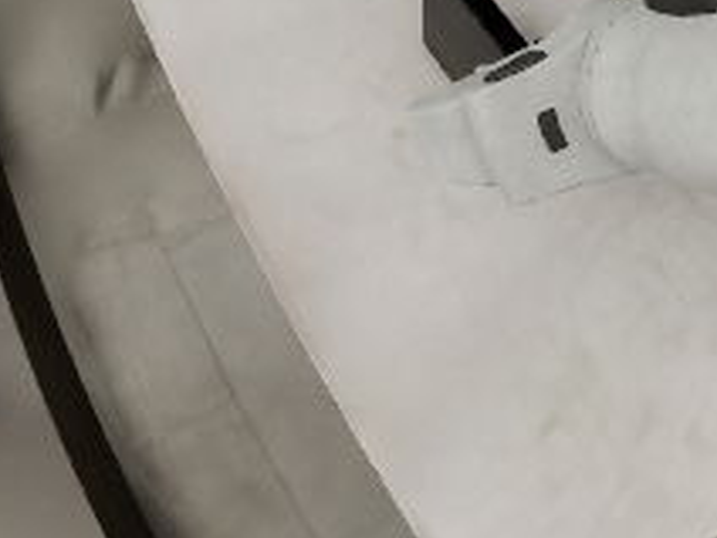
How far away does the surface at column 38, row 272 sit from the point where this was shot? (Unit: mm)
1478 mm
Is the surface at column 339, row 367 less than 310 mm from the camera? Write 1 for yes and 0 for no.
0
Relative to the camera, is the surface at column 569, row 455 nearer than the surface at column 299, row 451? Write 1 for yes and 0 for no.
1
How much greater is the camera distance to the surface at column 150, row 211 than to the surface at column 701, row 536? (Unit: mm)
981 mm
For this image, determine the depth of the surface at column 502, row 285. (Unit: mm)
594 mm
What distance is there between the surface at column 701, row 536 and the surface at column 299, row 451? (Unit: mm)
880 mm
